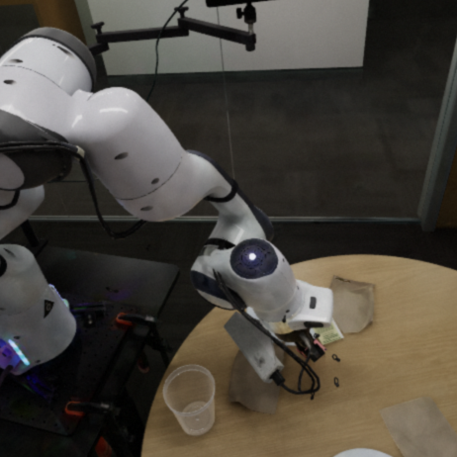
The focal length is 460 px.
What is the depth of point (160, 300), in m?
1.091
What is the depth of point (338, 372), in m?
0.929
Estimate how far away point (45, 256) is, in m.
1.238
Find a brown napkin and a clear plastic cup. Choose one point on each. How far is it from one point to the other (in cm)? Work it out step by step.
Brown napkin: pixel (424, 442), depth ≈ 81.0 cm
Clear plastic cup: pixel (186, 388), depth ≈ 87.3 cm
Offset in the image plane ≈ 43.2 cm
Depth offset = 87.3 - 81.0 = 6.3 cm
Straight-line distance = √(offset in the image plane² + depth offset²) = √(43.2² + 6.3²) = 43.7 cm
